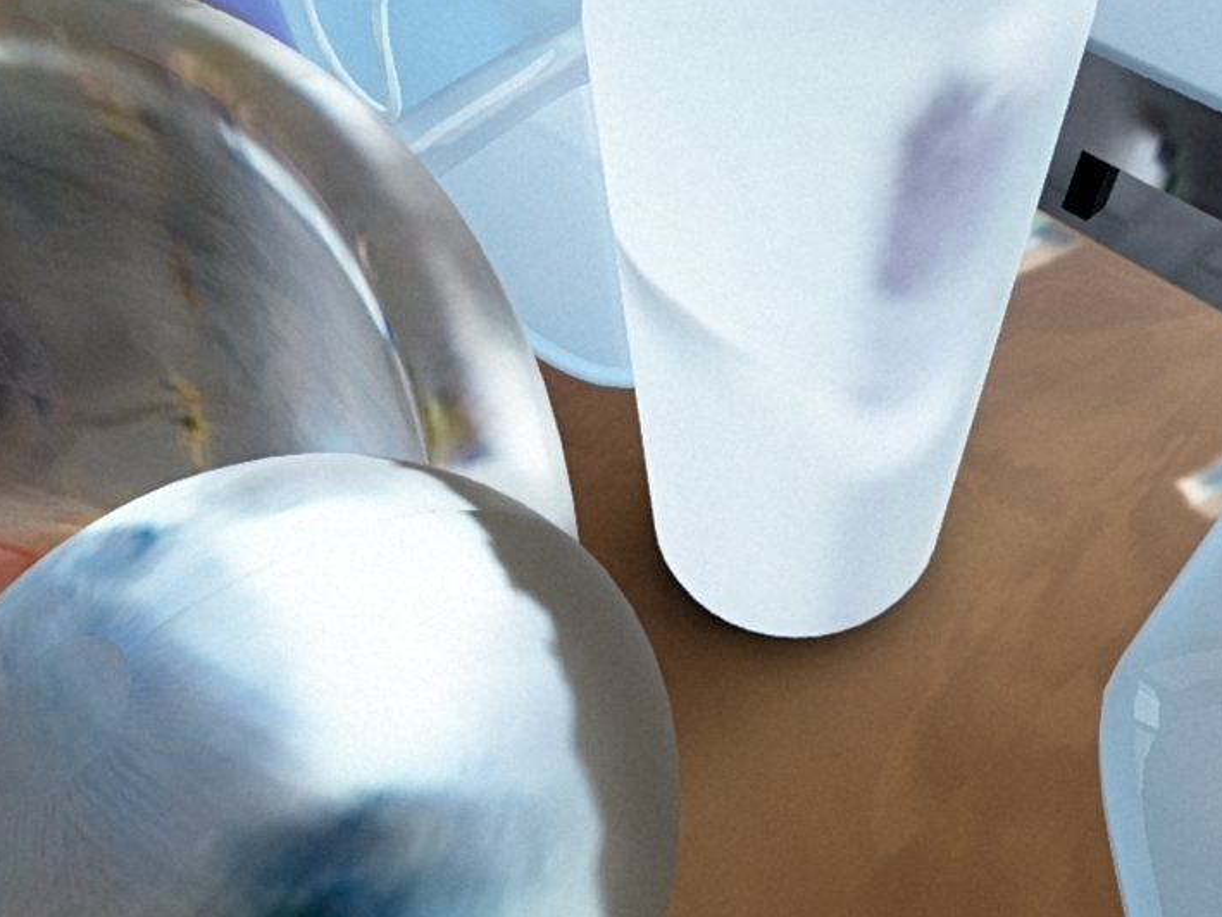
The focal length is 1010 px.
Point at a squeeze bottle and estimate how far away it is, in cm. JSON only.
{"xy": [810, 376], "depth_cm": 12.5}
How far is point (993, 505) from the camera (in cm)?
20.2
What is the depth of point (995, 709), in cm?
18.0
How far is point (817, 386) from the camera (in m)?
0.127
